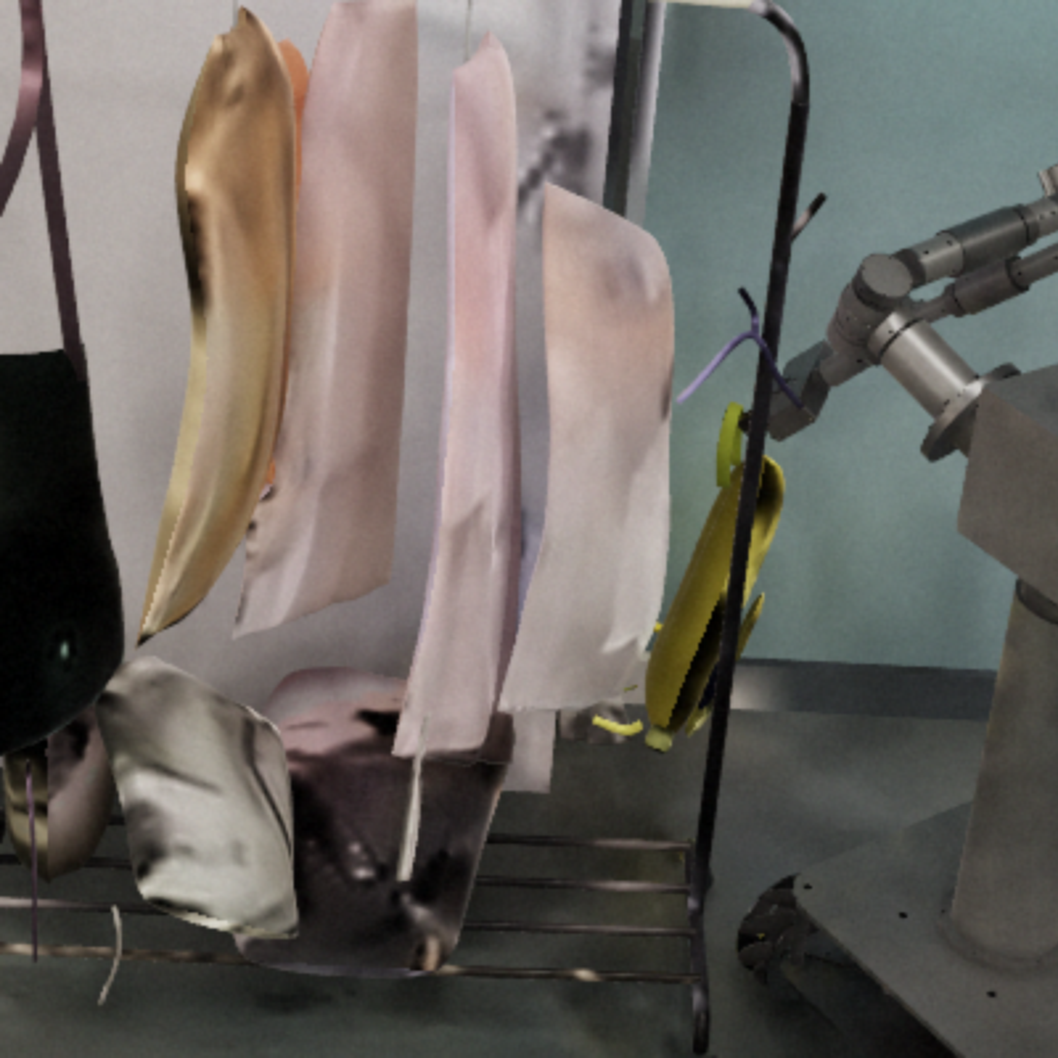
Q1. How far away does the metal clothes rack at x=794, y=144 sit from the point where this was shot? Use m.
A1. The distance from the camera to the metal clothes rack at x=794, y=144 is 3.21 meters.

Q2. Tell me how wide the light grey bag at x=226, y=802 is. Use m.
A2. The breadth of the light grey bag at x=226, y=802 is about 0.23 meters.

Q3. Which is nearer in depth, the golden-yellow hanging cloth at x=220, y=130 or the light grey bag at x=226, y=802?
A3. In the depth comparison of the golden-yellow hanging cloth at x=220, y=130 and the light grey bag at x=226, y=802, the closer one is the golden-yellow hanging cloth.

